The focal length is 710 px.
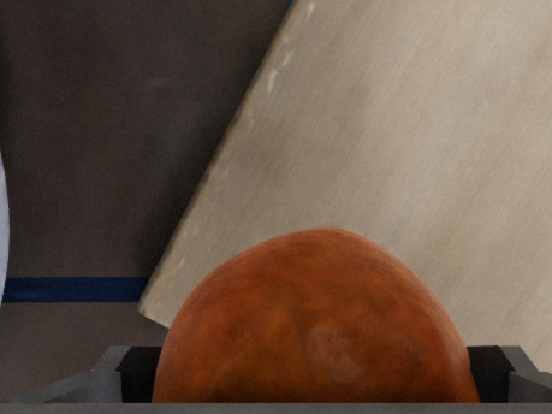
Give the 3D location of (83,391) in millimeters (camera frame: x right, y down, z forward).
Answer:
(-37, 36, 139)

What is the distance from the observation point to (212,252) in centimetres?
23.9

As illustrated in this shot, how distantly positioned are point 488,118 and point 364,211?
0.163 ft

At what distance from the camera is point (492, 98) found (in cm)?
22.3

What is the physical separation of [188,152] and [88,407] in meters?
0.147

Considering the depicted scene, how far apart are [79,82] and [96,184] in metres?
0.036

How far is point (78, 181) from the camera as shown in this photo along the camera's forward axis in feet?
0.834

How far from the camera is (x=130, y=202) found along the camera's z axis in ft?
0.835

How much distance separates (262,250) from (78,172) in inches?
4.95

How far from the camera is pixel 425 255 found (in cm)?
23.4

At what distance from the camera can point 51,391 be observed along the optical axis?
13.6 cm

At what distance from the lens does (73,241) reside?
259mm

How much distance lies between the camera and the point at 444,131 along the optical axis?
8.90 inches

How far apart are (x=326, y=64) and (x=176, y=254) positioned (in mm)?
80

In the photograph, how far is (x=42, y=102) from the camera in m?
0.250

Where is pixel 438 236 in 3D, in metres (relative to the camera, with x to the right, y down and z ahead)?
(0.054, 0.010, 0.232)

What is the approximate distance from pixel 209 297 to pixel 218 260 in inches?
3.89

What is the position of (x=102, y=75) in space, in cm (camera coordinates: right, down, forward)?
(-5.9, -4.5, 24.7)

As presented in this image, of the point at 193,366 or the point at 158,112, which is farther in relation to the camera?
the point at 158,112
